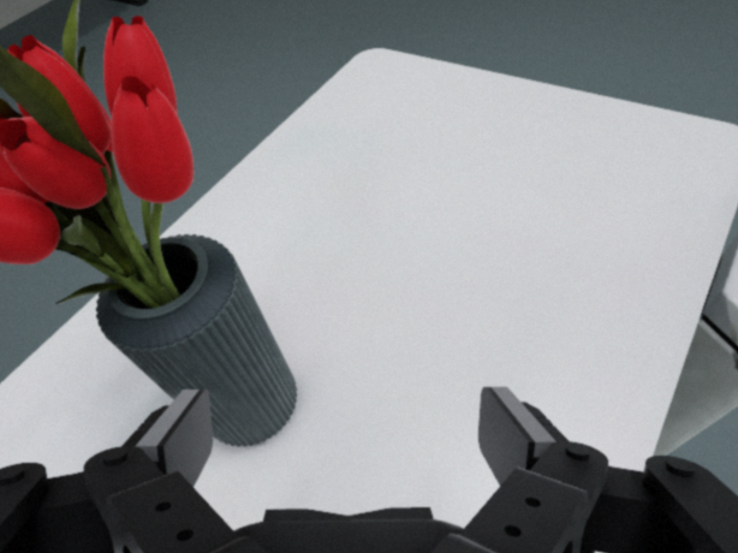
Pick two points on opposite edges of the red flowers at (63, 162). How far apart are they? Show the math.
Real size ≈ 12.3 cm
Edge pixels: (8, 263), (142, 19)
Apparent size = √((142 − 8)² + (263 − 19)²) = 278 px
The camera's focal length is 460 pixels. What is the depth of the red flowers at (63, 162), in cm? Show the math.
Distance from the camera = focal length × real size / apparent size = 460 × 12.3 / 278 = 20.4 cm
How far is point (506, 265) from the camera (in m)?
0.507
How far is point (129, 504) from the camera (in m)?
0.077
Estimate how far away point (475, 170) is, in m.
0.597
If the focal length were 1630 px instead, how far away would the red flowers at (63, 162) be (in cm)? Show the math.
Distance from the camera = focal length × real size / apparent size = 1630 × 12.3 / 278 = 72.1 cm
